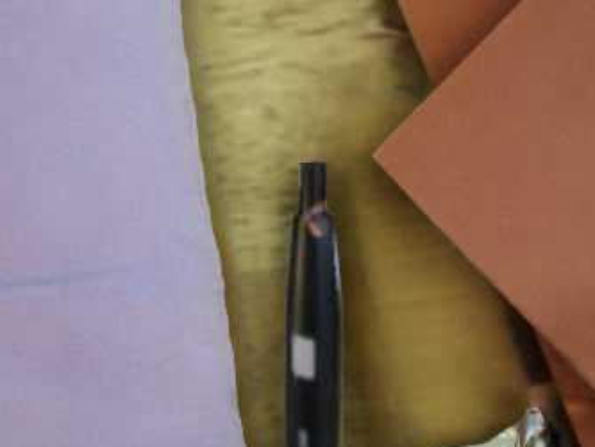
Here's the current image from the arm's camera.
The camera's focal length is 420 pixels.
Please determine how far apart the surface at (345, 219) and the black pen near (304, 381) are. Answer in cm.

3.5

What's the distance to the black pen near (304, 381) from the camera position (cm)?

9.0

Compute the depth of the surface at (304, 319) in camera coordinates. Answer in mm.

87

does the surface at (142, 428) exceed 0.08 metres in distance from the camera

yep

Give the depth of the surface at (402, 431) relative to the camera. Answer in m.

0.106

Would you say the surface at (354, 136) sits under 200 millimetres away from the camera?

yep

